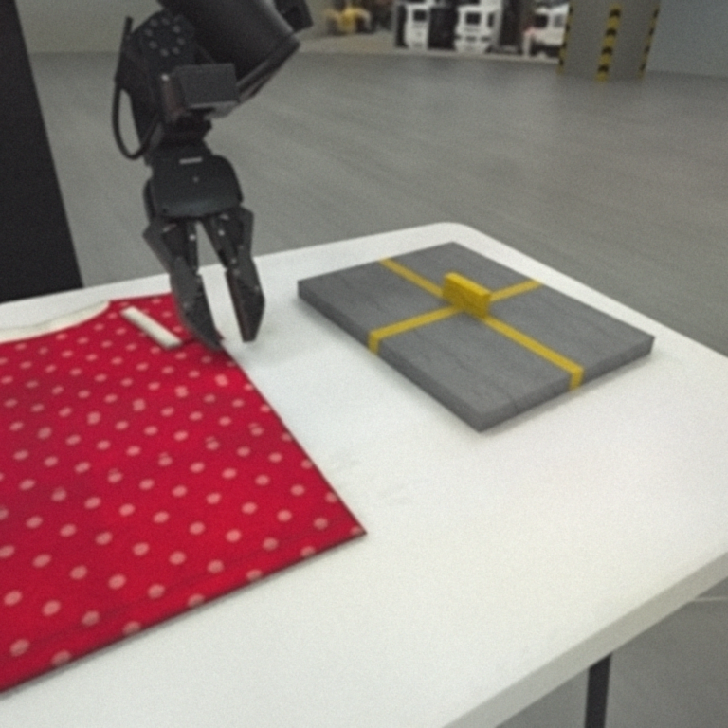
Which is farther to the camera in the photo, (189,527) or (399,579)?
(189,527)

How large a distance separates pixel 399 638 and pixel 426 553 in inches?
2.52

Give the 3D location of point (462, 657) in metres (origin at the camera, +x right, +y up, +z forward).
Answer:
(0.053, -0.160, 0.339)

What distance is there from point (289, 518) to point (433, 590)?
10.5 cm

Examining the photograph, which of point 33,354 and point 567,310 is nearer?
point 33,354

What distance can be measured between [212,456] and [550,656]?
0.867ft

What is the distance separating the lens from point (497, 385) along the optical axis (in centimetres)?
52.8

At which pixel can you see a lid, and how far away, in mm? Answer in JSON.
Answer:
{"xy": [523, 344], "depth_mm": 587}

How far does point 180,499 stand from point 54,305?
35.9cm

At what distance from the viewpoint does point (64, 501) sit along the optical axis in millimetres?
423

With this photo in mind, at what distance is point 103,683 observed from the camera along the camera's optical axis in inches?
12.67

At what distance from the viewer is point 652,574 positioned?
1.278 ft

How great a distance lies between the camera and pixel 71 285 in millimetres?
1061

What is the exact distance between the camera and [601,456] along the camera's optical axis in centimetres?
48.5

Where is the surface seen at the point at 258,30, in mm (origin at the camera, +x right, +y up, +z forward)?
(-94, 298, 557)

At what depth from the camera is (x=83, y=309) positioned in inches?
25.87

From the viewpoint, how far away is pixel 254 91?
1.925ft

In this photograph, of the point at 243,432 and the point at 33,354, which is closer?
the point at 243,432
